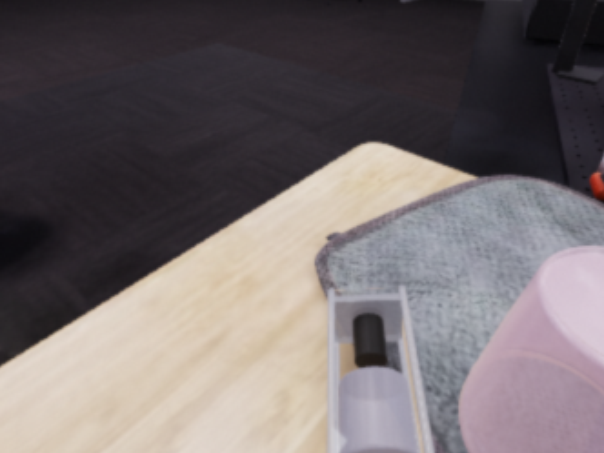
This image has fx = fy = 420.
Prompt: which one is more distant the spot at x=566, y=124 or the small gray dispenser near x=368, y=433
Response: the spot at x=566, y=124

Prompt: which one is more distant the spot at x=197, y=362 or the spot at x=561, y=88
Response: the spot at x=561, y=88

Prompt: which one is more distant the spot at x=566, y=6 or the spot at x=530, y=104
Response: the spot at x=566, y=6

